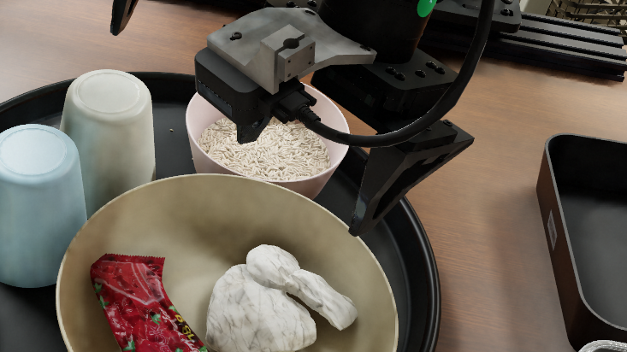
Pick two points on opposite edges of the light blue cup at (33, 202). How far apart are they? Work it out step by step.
True span ≈ 10.6 cm
Opposite edges: (23, 287), (43, 124)
Span in pixels = sqrt((43 - 23)^2 + (287 - 124)^2) = 164 px
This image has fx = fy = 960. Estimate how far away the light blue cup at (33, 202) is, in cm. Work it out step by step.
Depth = focal length * true span / span in pixels = 960 * 10.6 / 164 = 62.0 cm
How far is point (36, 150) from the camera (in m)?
0.590
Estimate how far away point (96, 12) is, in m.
0.869
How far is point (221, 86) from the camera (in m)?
0.476
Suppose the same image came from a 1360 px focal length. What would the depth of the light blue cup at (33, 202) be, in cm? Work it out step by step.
Depth = focal length * true span / span in pixels = 1360 * 10.6 / 164 = 87.9 cm
